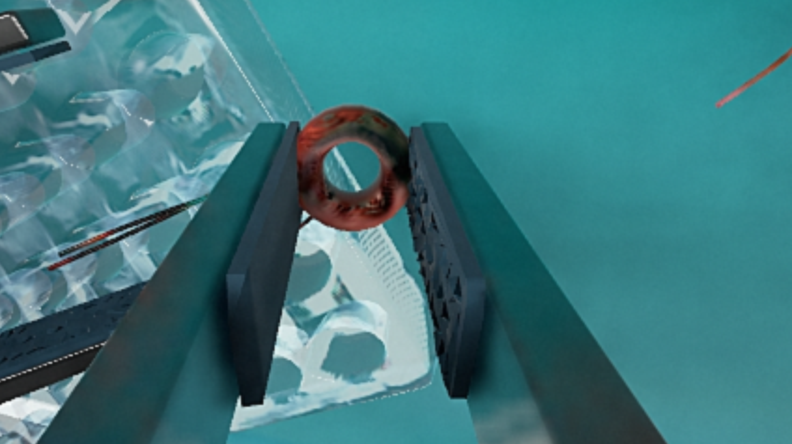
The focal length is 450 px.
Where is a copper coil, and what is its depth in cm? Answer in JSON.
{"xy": [346, 120], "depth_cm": 8.6}
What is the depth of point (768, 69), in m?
0.076
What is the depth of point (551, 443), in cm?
3.1
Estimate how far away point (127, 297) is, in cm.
12.1
